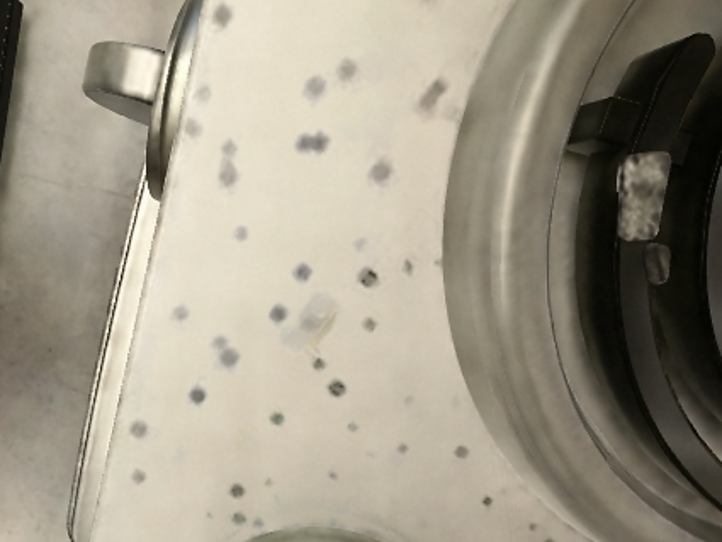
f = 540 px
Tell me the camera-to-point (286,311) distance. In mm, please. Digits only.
91

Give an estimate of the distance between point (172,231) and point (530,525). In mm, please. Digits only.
84

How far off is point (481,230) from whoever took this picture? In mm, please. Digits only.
85

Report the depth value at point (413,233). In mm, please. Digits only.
93

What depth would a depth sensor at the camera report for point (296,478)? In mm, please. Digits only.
95

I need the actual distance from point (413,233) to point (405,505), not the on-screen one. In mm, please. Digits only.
49

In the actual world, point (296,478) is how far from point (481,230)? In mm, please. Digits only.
53

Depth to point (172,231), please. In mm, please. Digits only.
85

